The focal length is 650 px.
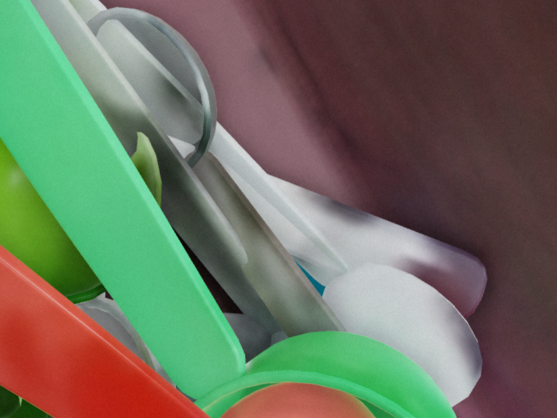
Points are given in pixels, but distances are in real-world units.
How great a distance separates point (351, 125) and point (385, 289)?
4.1 centimetres

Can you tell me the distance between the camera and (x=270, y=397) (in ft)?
0.38

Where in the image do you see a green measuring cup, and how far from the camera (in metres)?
[70, 169], 0.109 metres

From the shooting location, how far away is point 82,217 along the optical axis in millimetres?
111

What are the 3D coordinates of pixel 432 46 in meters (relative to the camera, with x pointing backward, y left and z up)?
(-0.123, -0.029, 0.031)

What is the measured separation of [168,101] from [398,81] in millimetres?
49

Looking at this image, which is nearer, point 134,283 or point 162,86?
point 134,283

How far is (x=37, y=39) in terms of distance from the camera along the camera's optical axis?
106 millimetres

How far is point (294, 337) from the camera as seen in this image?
13.1cm

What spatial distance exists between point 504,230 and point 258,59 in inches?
2.77

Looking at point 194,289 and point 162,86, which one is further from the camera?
point 162,86

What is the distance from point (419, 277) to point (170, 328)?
5.9 centimetres

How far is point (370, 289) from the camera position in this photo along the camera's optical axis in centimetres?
13.6

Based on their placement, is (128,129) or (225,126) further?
(225,126)

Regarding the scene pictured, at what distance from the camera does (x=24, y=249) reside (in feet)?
0.41

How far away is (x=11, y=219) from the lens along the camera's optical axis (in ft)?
0.41

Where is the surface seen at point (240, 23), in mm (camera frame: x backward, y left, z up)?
(-157, 9, 45)

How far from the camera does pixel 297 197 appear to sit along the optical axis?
142 millimetres
